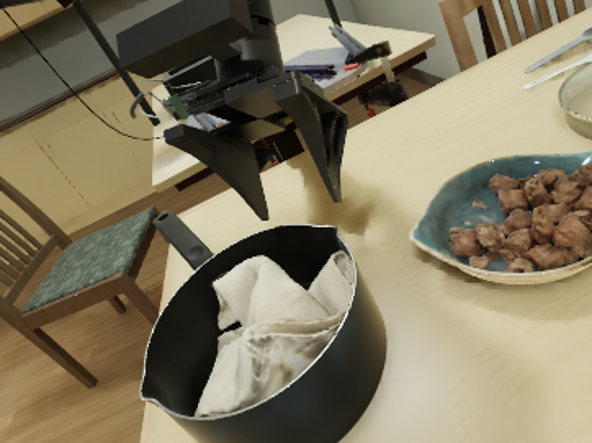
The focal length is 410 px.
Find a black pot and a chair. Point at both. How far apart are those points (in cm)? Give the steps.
Black pot: at (179, 388), depth: about 38.3 cm
Chair: at (74, 273), depth: about 154.2 cm
Difference across the image: about 79.2 cm
Depth difference = 154.2 - 38.3 = 115.9 cm
Straight-line distance = sqrt(difference across the image^2 + depth difference^2) = sqrt(79.2^2 + 115.9^2) = 140.4 cm
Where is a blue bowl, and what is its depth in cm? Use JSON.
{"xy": [460, 211], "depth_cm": 47.3}
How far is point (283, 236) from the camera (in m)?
0.450
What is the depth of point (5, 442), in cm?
160.6
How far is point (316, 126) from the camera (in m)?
0.310
